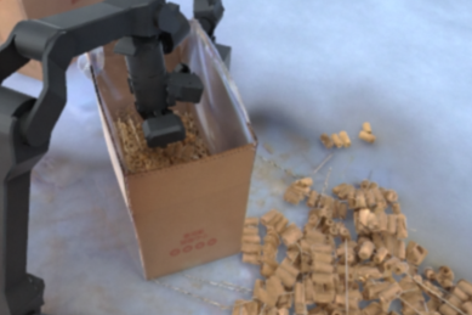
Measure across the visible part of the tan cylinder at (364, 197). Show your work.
True size ≈ 11.3 cm
Opposite edges: (347, 199), (397, 196)
Apparent size = √((397 - 347)² + (199 - 196)²) = 50 px
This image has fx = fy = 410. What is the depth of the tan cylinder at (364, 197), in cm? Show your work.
Depth = focal length × true size / apparent size = 410 × 11.3 / 50 = 92.7 cm
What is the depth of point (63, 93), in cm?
42.3
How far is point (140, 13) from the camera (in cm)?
53.5
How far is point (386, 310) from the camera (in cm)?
78.9
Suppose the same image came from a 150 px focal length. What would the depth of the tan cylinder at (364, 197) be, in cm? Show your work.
Depth = focal length × true size / apparent size = 150 × 11.3 / 50 = 33.9 cm
